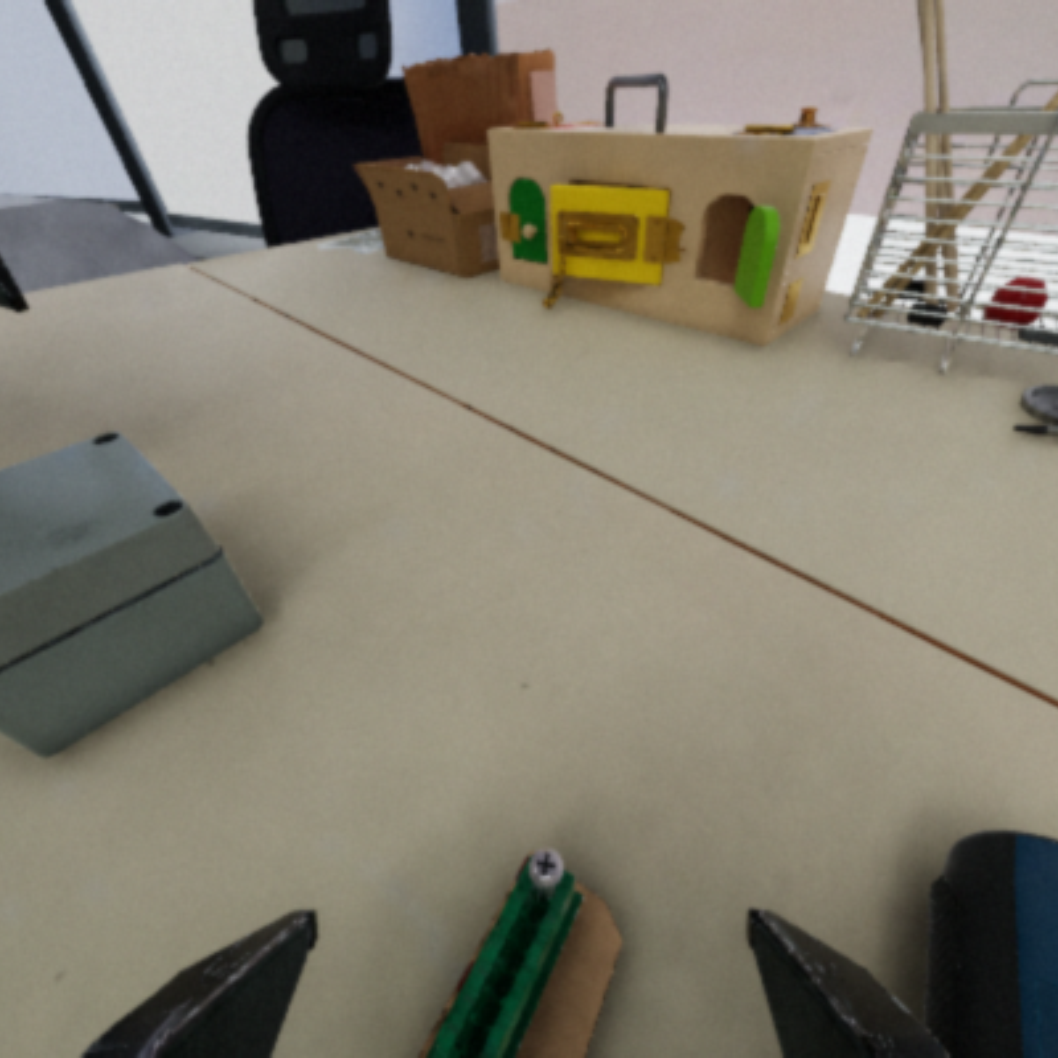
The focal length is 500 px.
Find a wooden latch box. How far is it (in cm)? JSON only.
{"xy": [583, 204], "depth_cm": 41.6}
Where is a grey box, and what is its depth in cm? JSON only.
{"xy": [22, 699], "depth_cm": 14.8}
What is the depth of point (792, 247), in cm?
35.5
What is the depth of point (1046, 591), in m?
0.205
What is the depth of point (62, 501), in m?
0.165
